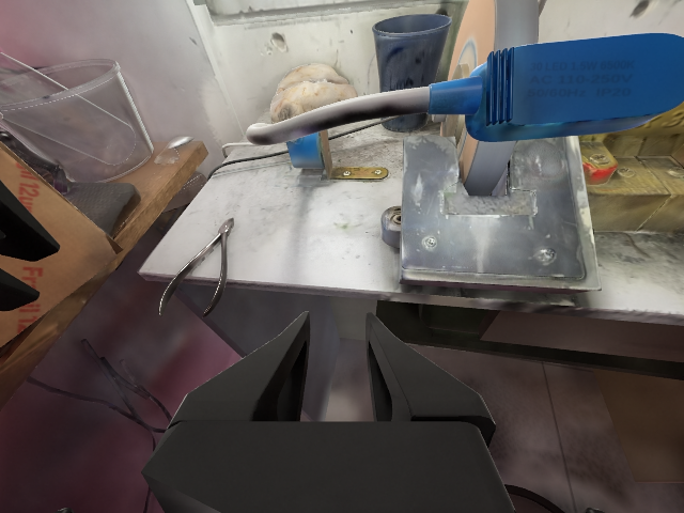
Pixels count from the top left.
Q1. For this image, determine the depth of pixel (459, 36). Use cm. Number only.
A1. 22.6

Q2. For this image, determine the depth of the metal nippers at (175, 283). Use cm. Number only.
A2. 21.6

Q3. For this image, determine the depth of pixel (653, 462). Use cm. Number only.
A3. 73.5

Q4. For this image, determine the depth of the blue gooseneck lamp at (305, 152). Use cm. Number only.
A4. 26.9

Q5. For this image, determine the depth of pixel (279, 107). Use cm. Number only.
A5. 32.9

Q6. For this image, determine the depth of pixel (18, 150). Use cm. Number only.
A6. 31.5

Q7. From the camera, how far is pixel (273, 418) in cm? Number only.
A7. 7.7

